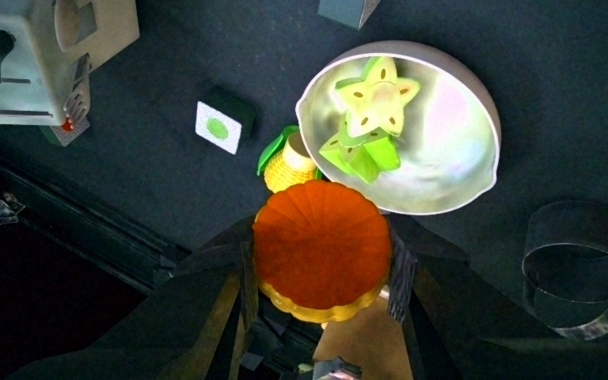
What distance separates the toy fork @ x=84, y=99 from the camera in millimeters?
257mm
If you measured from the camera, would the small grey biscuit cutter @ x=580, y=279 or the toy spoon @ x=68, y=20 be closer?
the toy spoon
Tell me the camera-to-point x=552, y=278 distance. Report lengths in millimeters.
277mm
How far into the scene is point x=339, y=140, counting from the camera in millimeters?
265mm
